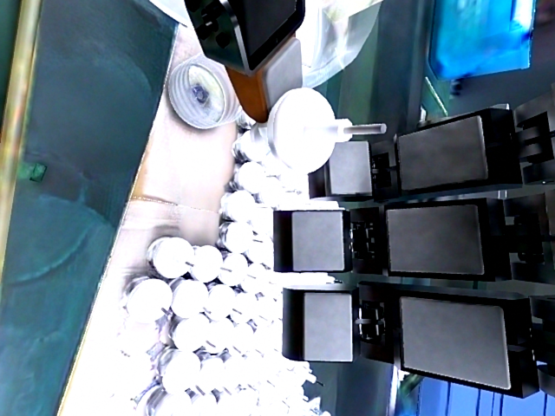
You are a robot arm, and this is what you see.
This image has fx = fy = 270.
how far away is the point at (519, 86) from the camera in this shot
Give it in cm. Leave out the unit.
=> 132.3
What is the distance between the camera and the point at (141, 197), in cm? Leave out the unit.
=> 24.2
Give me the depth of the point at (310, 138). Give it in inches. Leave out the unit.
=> 4.4
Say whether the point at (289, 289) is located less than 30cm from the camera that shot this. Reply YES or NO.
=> YES
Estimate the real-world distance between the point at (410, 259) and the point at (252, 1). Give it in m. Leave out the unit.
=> 0.106
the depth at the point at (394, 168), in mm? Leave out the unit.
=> 139
